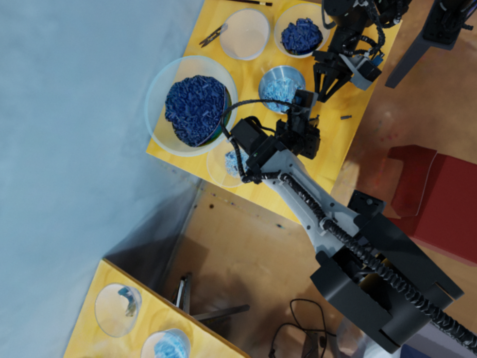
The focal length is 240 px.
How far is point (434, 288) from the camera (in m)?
0.22
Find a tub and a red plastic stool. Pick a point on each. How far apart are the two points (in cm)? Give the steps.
Tub: pixel (108, 300), depth ≈ 76.4 cm
Red plastic stool: pixel (442, 204), depth ≈ 77.9 cm
Difference in the image plane ≈ 111.8 cm
Depth difference = 77.9 - 76.4 = 1.5 cm
Total distance = √(difference in the image plane² + depth difference²) = √(111.8² + 1.5²) = 111.8 cm
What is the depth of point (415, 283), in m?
0.21
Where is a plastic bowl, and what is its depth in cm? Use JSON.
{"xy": [240, 27], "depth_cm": 72.7}
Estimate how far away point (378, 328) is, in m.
0.22
